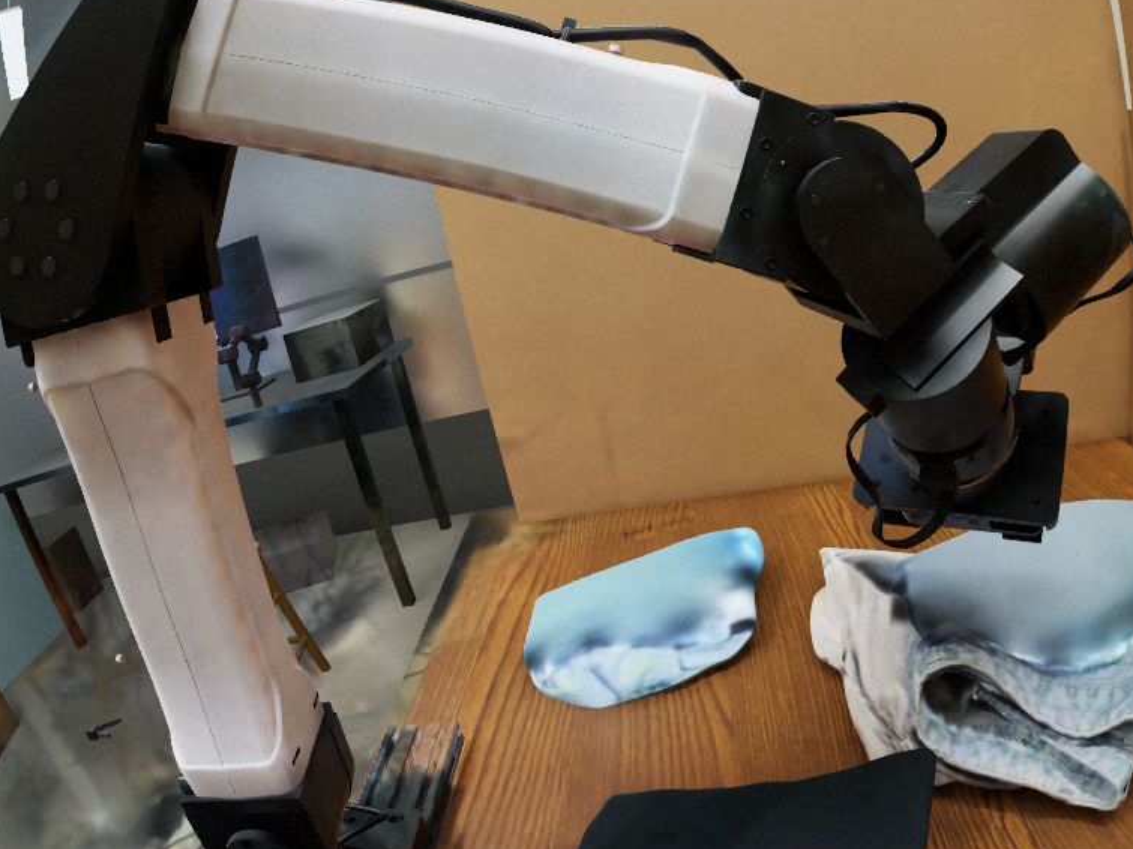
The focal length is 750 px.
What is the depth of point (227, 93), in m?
0.181
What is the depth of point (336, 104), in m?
0.192
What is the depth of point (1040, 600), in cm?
42.7
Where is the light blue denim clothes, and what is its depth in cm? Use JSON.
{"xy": [1129, 624], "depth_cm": 38.6}
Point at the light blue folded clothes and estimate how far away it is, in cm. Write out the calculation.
Pixel: (577, 632)
Edge pixels: (528, 669), (757, 585)
Span in the image = √((757 - 528)² + (669 - 585)²) = 244 px
Real span ≈ 20.3 cm
Depth = focal length · real span / span in the image = 750 · 20.3 / 244 = 62.4 cm
